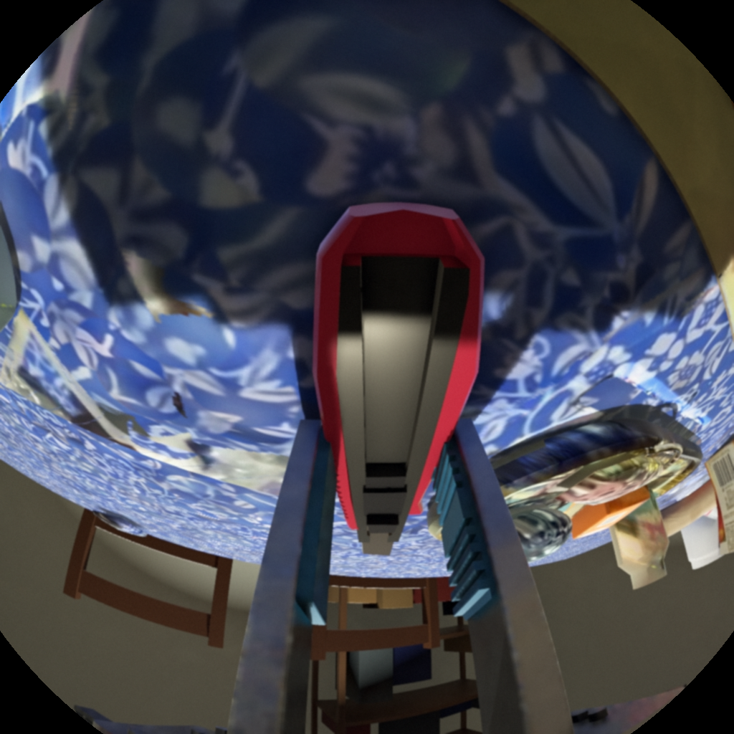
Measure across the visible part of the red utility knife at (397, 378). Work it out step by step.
Real size ≈ 3.2 cm
Edges: (313, 375), (473, 382)
Apparent size = √((473 − 313)² + (382 − 375)²) = 160 px
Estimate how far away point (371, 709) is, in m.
0.853
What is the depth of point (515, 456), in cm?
9.9
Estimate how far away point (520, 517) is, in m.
0.124
